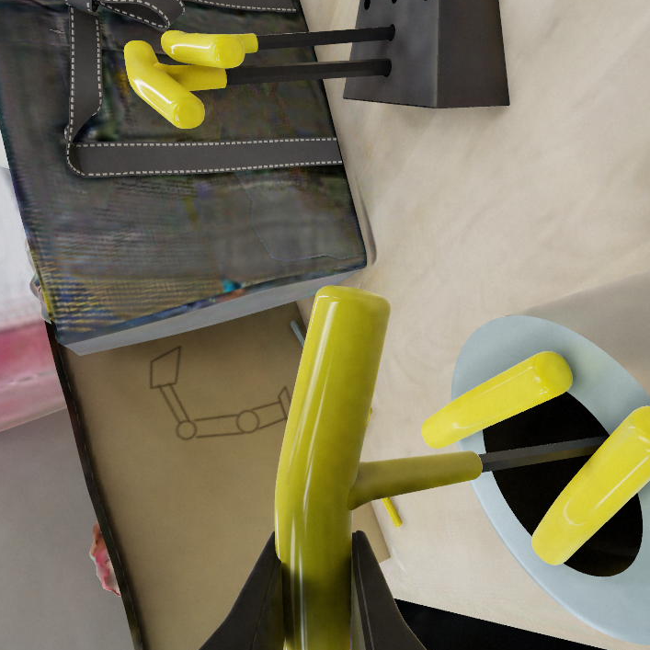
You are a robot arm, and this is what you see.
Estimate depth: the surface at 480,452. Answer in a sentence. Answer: From the viewpoint of this photo, the surface at 480,452 is 20.5 centimeters away.
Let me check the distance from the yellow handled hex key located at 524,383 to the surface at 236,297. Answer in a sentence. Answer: As the crow flies, the yellow handled hex key located at 524,383 to the surface at 236,297 is 43.1 centimeters.
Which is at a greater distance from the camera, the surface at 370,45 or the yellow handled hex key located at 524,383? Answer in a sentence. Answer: Comparing the yellow handled hex key located at 524,383 and the surface at 370,45, the more distant object is the surface at 370,45.
